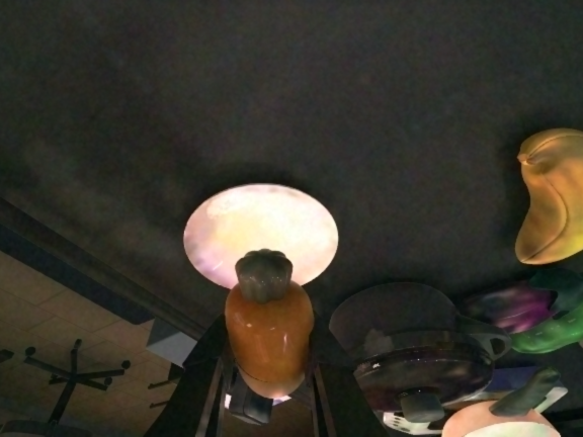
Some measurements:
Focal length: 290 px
Query: What's the depth to the point at (544,187)? In inches, please. Reply in plain English.
Result: Estimated at 6.3 in.
Query: What's the depth to the grey pot @ (384,325)? In inches, please. Reply in plain English.
Result: Estimated at 8.3 in.
Query: What's the depth to the brown pot lid @ (408,384)? In inches, please. Reply in plain English.
Result: Estimated at 8.2 in.
Query: What's the depth to the bulb-shaped toy @ (267,363)? In inches, please. Reply in plain English.
Result: Estimated at 4.1 in.
Query: What's the depth to the purple eggplant @ (526,300)? In inches, please. Reply in plain English.
Result: Estimated at 9.1 in.
Query: What's the depth to the yellow banana @ (552,224)? In inches, please. Reply in plain English.
Result: Estimated at 6.9 in.
